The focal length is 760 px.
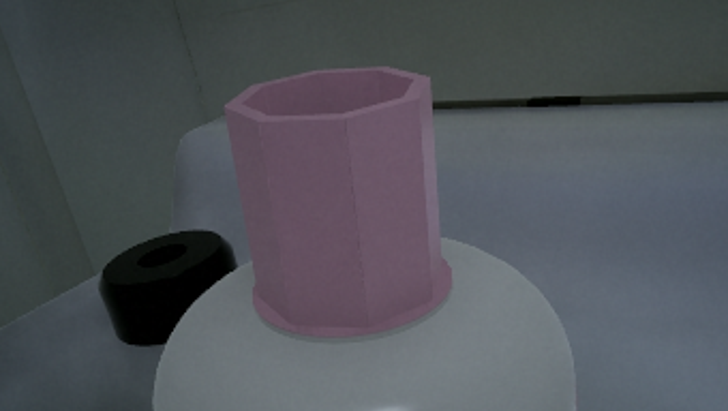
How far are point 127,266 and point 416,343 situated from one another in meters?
0.234

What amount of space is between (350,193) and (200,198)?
29.2 centimetres

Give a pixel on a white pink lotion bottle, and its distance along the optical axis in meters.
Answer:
(320,341), 0.067 meters

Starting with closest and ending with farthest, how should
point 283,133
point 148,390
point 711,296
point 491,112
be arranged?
point 283,133 < point 711,296 < point 148,390 < point 491,112

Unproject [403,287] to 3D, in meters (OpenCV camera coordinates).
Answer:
(0.004, 0.007, 0.068)

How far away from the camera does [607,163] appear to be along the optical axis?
0.753 ft

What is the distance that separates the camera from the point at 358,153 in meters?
0.061

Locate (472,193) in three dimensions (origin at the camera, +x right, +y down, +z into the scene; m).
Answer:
(0.037, -0.004, 0.257)

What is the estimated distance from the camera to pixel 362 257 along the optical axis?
0.064m

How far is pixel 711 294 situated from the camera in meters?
0.209

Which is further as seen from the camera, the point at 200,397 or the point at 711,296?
the point at 711,296

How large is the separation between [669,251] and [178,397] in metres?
0.182

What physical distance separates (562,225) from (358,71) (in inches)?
6.90

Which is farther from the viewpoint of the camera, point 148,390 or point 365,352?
point 148,390

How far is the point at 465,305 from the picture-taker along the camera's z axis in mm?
71

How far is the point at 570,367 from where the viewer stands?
0.072m

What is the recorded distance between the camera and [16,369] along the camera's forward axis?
270 millimetres

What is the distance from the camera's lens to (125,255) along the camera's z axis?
29.2 centimetres
